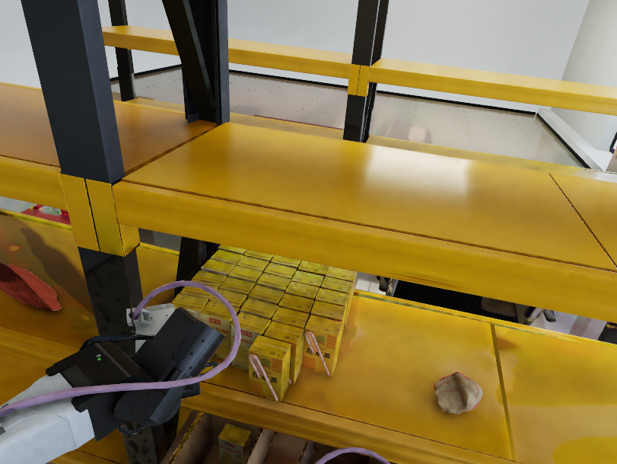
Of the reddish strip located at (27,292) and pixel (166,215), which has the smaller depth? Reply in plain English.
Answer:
Pixel (166,215) is closer to the camera.
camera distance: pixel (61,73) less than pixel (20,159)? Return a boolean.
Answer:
True
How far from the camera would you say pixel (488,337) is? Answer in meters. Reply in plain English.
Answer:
Close to 0.926 meters.
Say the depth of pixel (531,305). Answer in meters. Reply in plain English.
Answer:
0.504 meters or so.
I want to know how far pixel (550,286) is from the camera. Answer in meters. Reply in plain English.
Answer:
0.488 meters.
